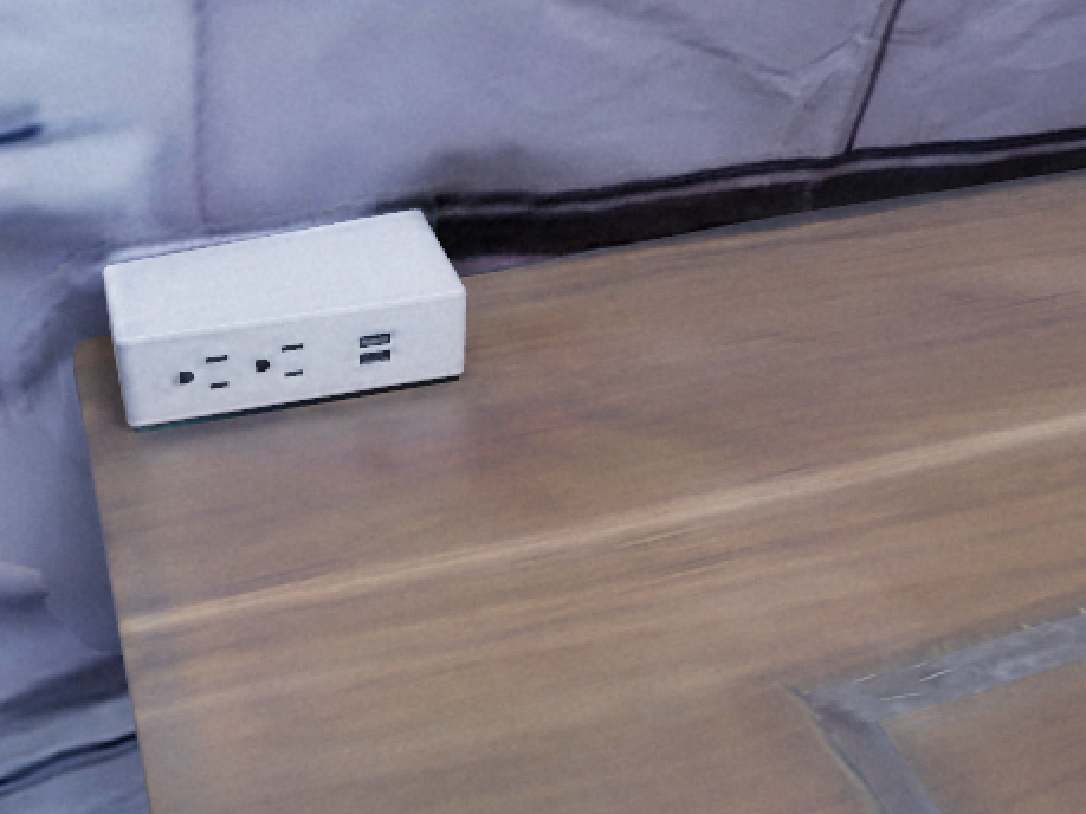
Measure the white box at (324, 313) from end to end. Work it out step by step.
Actual size ≈ 13.9 cm
Edge pixels: (113, 348), (465, 290)
Size in pixels = √((465 - 113)² + (348 - 290)²) = 357 px
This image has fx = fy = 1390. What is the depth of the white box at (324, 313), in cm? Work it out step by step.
Depth = focal length · actual size / size in pixels = 1390 · 13.9 / 357 = 54.1 cm
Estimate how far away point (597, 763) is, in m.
0.435
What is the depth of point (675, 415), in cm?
57.5
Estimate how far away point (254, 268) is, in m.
0.567
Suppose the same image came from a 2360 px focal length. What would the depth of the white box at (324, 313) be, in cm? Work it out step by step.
Depth = focal length · actual size / size in pixels = 2360 · 13.9 / 357 = 91.9 cm
